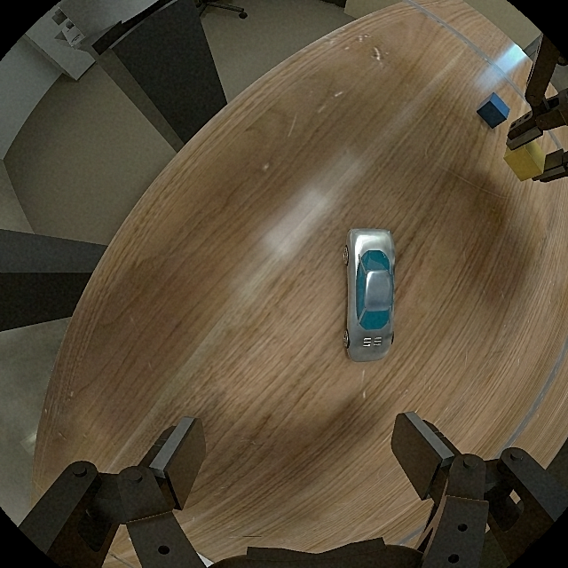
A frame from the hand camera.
### In which direction and by how much should the end effector translate sideways to align with the blue block at (492, 106) (mm)?
right 194

### To point the jaws dead-on at the yellow block at (528, 165), how much should they move horizontally and vertically in the gripper's own frame (mm)?
right 175, then up 154

### Tell me whether the grey toy car at (370, 307) sits left of the fingers.
no

### how far should the hand go to the side and up or down to be in front of point (441, 230)
Give it in mm.
right 114, then up 104

### Estimate how far point (265, 235) sits to the left or right of the gripper tips. Give it in mm.
left 19

